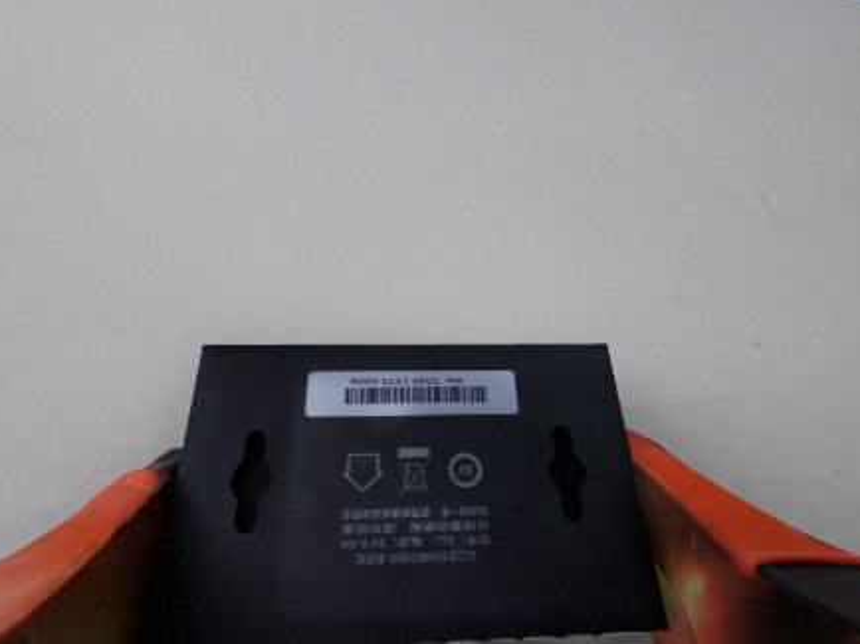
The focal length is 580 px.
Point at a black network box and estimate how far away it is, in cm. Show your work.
Position in the image: (490, 500)
Opposite edges: (174, 495), (637, 492)
Size in pixels = √((637 - 174)² + (495 - 492)²) = 463 px
Actual size ≈ 8.2 cm
Distance from the camera = focal length · actual size / size in pixels = 580 · 8.2 / 463 = 10.3 cm
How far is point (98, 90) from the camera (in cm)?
18.7
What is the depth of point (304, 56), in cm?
22.1
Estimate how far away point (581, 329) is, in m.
0.191
